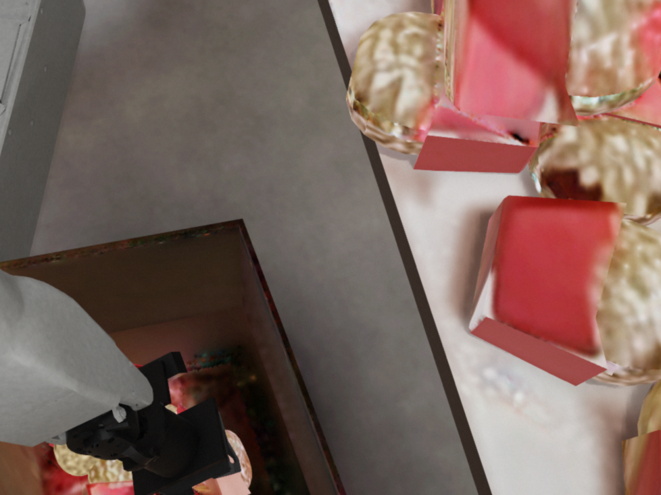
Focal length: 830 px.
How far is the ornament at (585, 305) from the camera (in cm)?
34.9
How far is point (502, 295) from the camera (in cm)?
34.1
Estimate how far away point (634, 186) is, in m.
0.36
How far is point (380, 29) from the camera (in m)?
0.39
